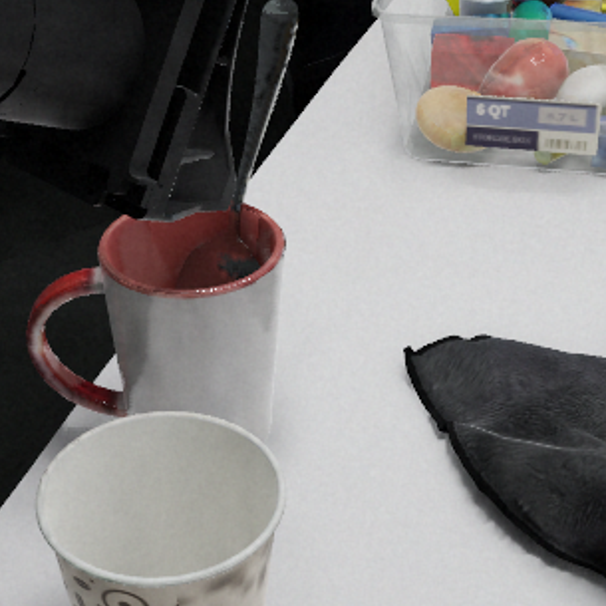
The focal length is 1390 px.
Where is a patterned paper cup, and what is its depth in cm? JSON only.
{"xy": [130, 489], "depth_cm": 53.3}
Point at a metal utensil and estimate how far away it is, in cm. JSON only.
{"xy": [235, 259], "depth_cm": 67.4}
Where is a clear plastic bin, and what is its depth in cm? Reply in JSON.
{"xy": [561, 66], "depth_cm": 84.8}
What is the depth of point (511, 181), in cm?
89.5
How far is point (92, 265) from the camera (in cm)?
227.0
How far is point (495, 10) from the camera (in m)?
1.04
